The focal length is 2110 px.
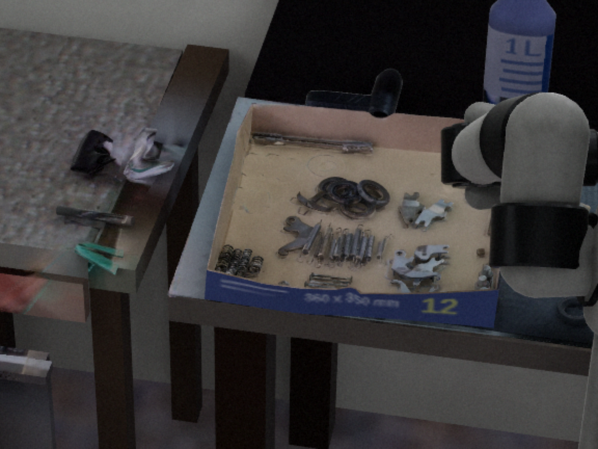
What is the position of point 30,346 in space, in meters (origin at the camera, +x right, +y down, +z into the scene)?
(-0.486, 0.221, 3.824)

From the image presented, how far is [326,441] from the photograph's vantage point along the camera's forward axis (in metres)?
3.675

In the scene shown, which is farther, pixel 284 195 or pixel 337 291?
pixel 284 195

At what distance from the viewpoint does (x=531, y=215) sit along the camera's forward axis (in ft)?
6.701

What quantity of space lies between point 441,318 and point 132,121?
31.83 inches

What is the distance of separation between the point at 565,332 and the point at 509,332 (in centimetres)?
6.8

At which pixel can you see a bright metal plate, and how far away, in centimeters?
(434, 212), 270.1 centimeters

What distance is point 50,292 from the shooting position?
9.748 ft

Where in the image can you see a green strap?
[89,248]

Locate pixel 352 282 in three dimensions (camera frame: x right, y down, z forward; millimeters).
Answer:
(66, 71, 2603)

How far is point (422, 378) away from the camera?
12.115 feet

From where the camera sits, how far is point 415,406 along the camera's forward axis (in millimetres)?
3736

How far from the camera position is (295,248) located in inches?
104.41

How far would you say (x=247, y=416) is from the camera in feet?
9.421

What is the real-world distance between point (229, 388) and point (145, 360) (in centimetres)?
96.3

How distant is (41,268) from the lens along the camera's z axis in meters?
2.964

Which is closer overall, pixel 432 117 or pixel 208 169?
pixel 432 117

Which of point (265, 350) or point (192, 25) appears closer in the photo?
point (265, 350)

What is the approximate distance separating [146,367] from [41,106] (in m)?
0.748
